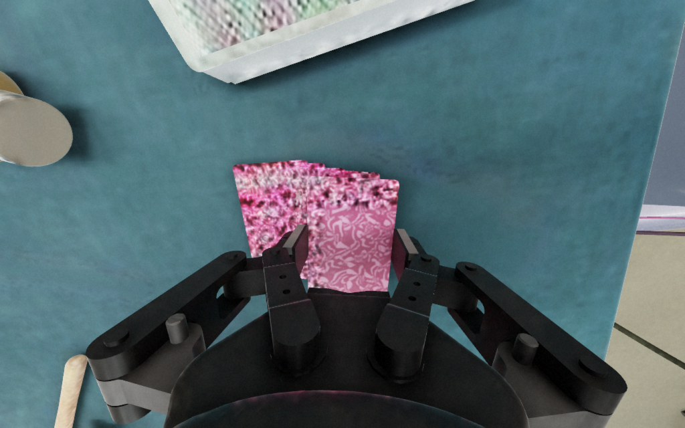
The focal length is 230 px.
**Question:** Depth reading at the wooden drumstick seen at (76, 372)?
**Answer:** ~23.2 centimeters

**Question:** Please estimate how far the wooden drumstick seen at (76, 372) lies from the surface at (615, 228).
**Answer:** ~49.8 centimeters

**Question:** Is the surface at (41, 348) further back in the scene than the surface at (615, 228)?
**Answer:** Yep

